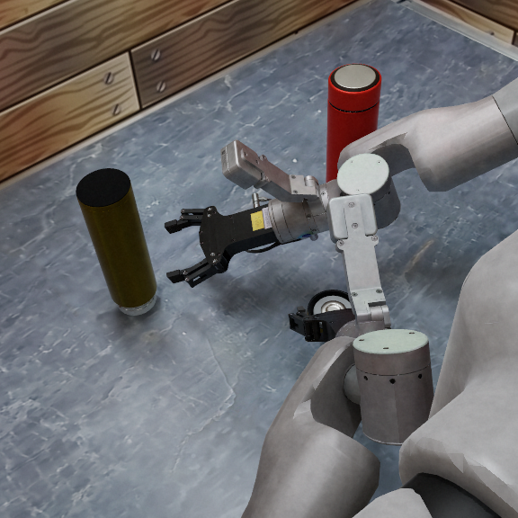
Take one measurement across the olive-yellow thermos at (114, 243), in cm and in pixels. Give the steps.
True size ≈ 6.3 cm
Edges: (95, 250), (143, 234)
Size in pixels = sqrt((143 - 95)^2 + (250 - 234)^2) = 51 px
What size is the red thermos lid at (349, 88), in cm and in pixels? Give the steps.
True size ≈ 6.4 cm
Edges: (328, 88), (381, 88)
Size in pixels = 381 - 328 = 53 px
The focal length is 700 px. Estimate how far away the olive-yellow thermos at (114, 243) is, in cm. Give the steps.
Distance from the camera = focal length * true size / size in pixels = 700 * 6.3 / 51 = 86.5 cm
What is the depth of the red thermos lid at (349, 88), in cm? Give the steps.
Distance from the camera = focal length * true size / size in pixels = 700 * 6.4 / 53 = 84.5 cm
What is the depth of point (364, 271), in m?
0.648
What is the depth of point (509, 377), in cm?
32.0
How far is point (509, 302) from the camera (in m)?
0.326
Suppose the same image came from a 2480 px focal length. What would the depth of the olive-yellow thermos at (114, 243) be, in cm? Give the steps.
Distance from the camera = focal length * true size / size in pixels = 2480 * 6.3 / 51 = 306.4 cm
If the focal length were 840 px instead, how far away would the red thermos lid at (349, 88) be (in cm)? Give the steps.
Distance from the camera = focal length * true size / size in pixels = 840 * 6.4 / 53 = 101.4 cm
